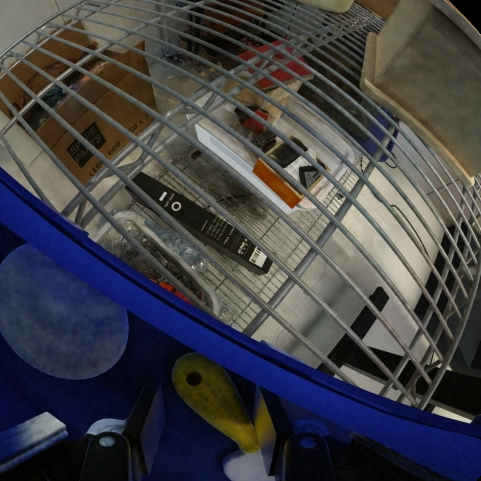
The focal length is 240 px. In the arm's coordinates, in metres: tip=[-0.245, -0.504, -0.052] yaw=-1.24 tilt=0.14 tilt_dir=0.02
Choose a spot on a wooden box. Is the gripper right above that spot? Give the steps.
Wooden box: pixel (400, 75)
Spot straight below the gripper: (208, 396)
Offset right in the image ≈ 0.139 m
Offset up in the image ≈ 0.196 m
Image right, in the arm's axes = (cos(yaw), sin(yaw)) = (cos(-1.24), sin(-1.24)) = (0.325, -0.946)
Image up, in the arm's axes = (-sin(yaw), cos(yaw)) = (0.946, 0.325)
Move = offset right × image right + offset up × image up = 0.139 × (0.325, -0.946) + 0.196 × (0.946, 0.325) = (0.231, -0.068) m
Goal = tip + move = (-0.245, -0.504) + (0.231, -0.068) = (-0.014, -0.572) m
Distance to move = √(0.231² + (-0.068)²) = 0.241 m
Lined up (within 0.02 m)? 0.241 ≥ 0.02, so no
